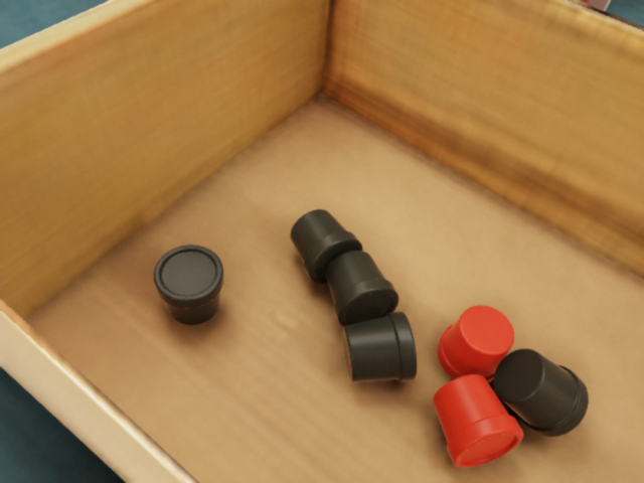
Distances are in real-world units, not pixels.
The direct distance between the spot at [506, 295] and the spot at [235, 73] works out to 18.2 centimetres.
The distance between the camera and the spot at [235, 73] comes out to 28.4 centimetres.
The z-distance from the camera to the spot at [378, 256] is 28.8 centimetres.
